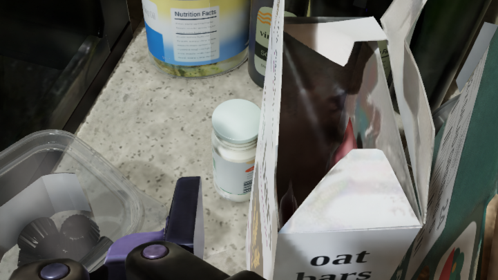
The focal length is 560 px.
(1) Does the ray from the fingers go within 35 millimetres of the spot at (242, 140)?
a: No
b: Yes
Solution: a
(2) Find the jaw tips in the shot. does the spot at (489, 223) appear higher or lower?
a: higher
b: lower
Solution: b
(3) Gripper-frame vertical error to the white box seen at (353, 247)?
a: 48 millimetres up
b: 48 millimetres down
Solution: b
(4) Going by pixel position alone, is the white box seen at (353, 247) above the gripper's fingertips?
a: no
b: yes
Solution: a
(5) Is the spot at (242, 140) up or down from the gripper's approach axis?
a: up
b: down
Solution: b
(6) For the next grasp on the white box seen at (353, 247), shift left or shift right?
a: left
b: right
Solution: b
